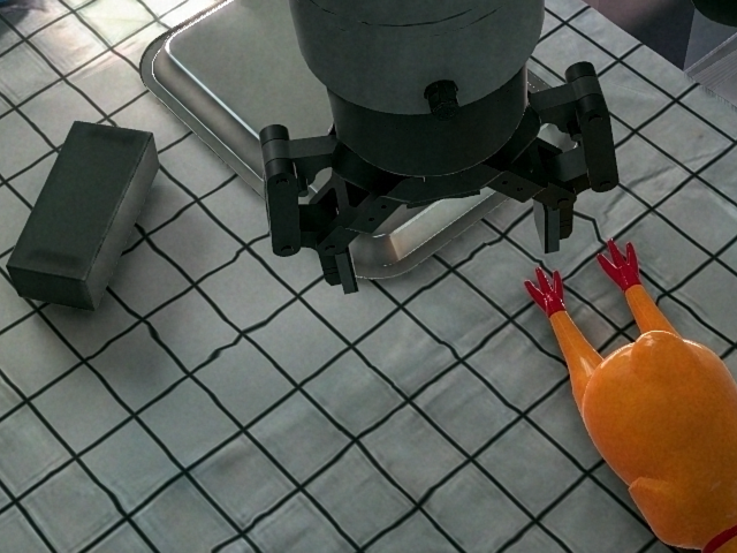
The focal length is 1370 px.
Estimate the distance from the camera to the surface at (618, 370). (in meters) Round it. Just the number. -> 0.68
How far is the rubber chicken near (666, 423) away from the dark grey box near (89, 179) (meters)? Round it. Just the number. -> 0.36
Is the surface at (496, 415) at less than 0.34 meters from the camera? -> No
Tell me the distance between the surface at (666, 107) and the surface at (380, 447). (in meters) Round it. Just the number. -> 0.29
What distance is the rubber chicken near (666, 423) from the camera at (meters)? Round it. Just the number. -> 0.65
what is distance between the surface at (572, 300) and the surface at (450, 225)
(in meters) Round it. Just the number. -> 0.09
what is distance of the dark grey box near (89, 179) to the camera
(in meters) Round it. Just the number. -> 0.79
